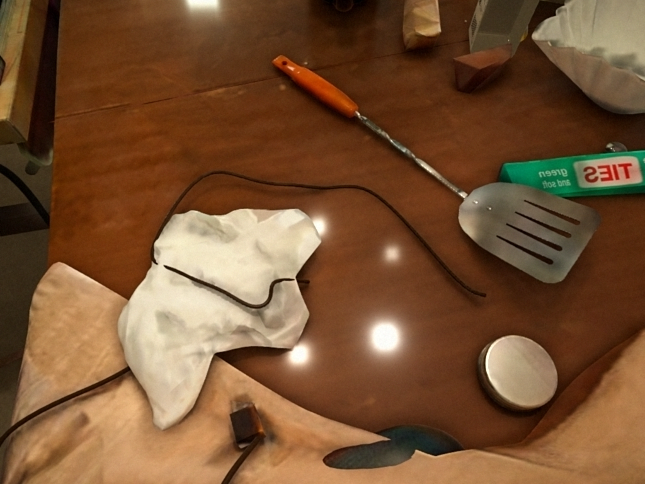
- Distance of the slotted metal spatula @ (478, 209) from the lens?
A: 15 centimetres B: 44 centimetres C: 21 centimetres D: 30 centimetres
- D
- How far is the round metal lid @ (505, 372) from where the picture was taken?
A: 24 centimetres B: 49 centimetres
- A
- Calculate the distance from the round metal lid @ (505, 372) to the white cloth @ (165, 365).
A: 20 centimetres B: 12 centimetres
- A
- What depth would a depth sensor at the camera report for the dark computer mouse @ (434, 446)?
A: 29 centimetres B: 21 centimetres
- B
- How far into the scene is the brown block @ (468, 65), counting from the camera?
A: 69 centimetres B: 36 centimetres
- B
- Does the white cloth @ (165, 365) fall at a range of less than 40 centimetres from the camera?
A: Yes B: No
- A
